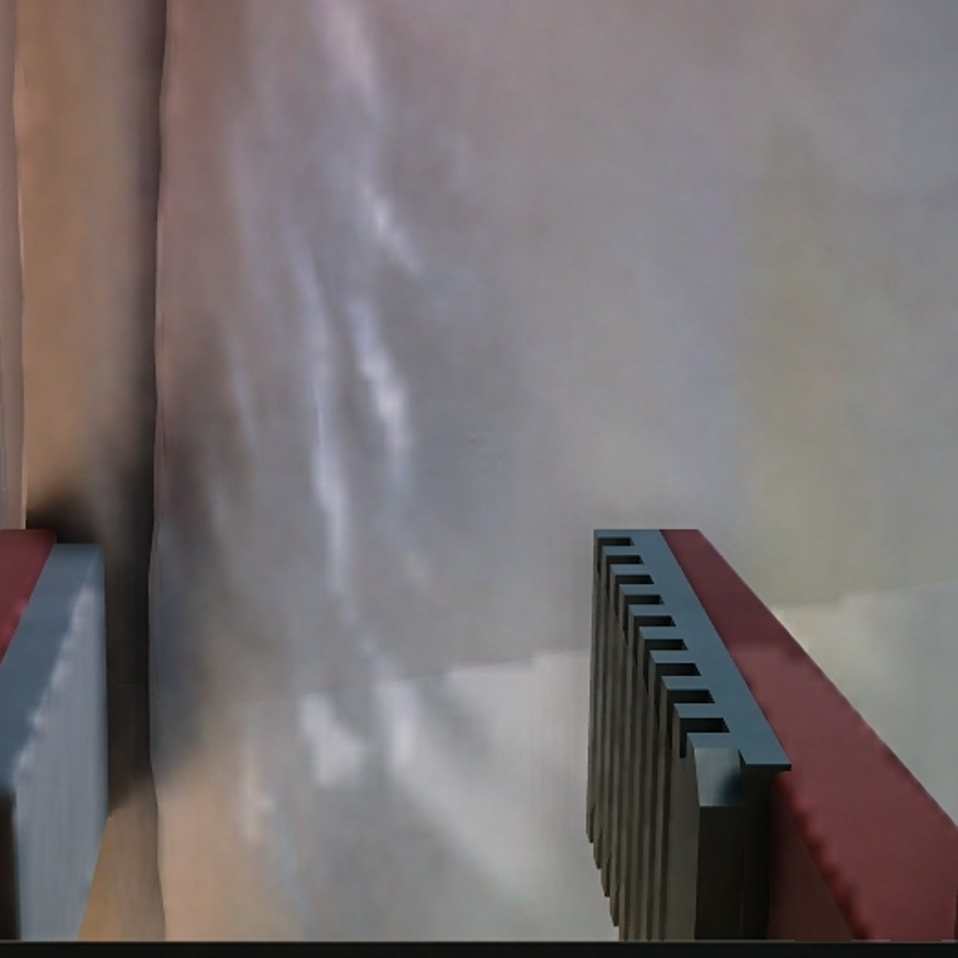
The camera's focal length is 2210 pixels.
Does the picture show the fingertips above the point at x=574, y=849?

Yes.

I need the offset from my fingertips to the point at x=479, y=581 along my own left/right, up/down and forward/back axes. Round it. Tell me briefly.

Shift 1 centimeter right, 0 centimeters up and 1 centimeter forward.

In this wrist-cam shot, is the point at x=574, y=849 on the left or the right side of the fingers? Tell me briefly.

Should be right.

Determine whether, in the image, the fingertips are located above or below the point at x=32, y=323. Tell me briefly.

The fingertips appear below the point at x=32, y=323 in the image.

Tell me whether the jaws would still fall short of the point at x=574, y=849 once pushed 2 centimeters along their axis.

No

